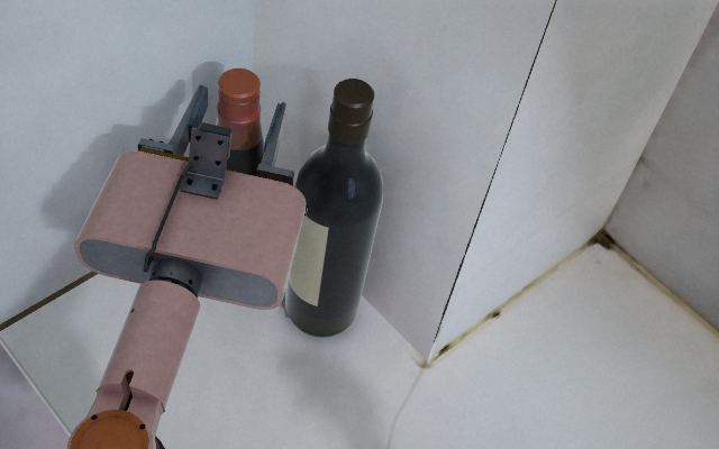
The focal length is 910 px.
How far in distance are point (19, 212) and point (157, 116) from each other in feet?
0.465

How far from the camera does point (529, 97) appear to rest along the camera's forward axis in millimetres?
604

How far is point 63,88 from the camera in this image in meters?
0.699

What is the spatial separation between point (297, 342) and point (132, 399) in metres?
0.317

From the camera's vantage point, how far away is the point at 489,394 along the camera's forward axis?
863mm

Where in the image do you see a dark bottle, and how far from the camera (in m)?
(352, 200), 0.713 m

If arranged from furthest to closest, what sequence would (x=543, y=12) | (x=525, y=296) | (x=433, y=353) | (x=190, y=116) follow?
(x=525, y=296) → (x=433, y=353) → (x=190, y=116) → (x=543, y=12)

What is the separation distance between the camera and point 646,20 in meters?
0.668

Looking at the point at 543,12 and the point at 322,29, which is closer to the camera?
the point at 543,12

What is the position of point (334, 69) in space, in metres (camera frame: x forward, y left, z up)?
(0.745, 0.021, 0.127)

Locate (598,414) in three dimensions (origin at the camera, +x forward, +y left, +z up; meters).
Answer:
(0.863, -0.225, -0.180)

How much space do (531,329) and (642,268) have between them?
5.94 inches

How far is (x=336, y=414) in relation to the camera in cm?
83.3

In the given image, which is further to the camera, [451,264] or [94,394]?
[94,394]

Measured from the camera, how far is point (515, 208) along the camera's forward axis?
2.457 feet

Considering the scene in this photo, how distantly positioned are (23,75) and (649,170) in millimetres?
577

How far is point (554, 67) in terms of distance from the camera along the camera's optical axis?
601 mm

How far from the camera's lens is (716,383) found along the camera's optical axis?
0.899 m
